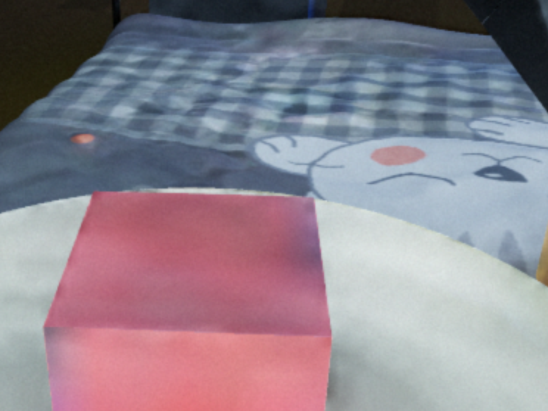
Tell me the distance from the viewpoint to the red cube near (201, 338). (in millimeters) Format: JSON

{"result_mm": 138}

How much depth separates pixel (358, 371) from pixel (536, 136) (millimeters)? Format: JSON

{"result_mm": 143}

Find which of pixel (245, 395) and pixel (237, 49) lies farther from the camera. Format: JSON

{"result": "pixel (237, 49)"}

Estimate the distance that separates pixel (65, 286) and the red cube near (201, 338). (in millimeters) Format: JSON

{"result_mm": 28}

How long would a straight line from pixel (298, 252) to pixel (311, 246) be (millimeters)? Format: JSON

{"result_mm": 4}

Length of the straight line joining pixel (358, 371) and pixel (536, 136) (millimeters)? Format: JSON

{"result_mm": 183}

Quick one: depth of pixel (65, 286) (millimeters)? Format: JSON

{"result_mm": 147}

